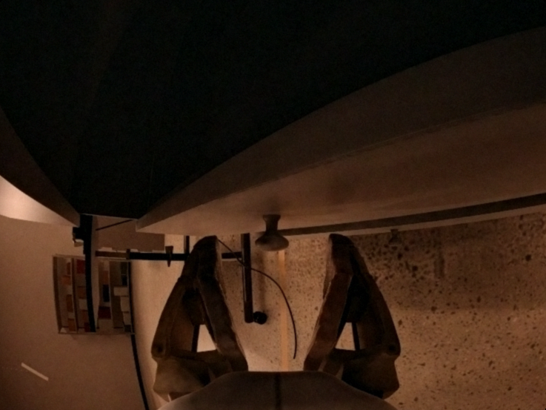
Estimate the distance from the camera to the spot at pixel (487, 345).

Around 28.5 centimetres

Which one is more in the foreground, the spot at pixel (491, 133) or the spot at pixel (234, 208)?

The spot at pixel (491, 133)

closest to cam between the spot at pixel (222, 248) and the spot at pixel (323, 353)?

The spot at pixel (323, 353)

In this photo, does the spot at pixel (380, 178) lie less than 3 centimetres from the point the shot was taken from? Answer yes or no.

No

